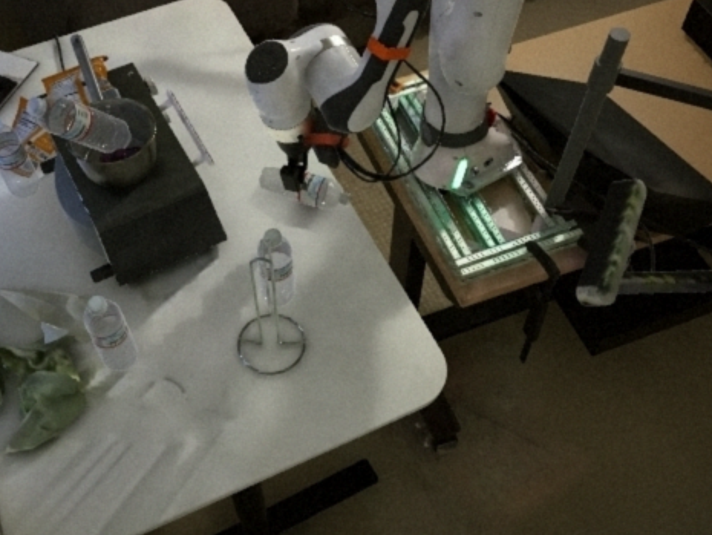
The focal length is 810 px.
By my estimate, point (127, 422) is 1.38 metres from the camera.
In this photo, of the black kitchen appliance @ (143, 226) and point (645, 502), the more distant one is point (645, 502).
Between point (372, 195) and point (199, 331), the one closer to the camera is point (199, 331).
The range from the camera to point (406, 353) is 1.47 metres.
The distance from the clear water bottle @ (11, 169) to the black kitchen appliance @ (143, 226) is 0.36 metres.
